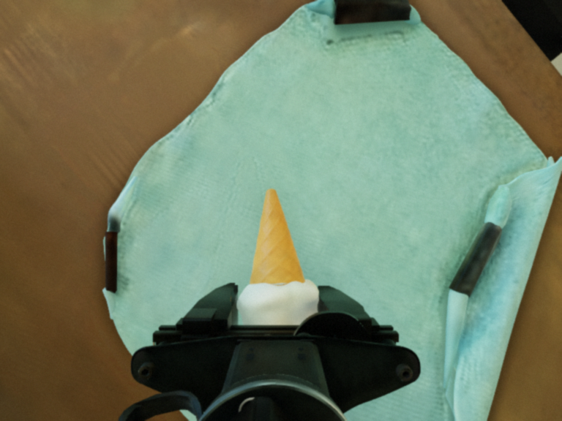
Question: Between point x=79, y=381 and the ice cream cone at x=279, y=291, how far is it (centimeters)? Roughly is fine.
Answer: Estimated: 17 centimetres.

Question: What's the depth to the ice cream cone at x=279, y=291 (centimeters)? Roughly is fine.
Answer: About 16 centimetres from the camera.

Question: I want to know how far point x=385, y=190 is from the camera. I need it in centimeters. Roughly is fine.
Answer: Looks like 23 centimetres.

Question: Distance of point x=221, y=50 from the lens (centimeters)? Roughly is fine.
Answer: It's about 23 centimetres away.

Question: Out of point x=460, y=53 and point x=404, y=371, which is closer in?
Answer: Point x=404, y=371 is closer to the camera.

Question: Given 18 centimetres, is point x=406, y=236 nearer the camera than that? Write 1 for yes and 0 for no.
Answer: 0

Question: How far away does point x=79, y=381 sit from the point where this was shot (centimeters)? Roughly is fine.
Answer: About 23 centimetres.

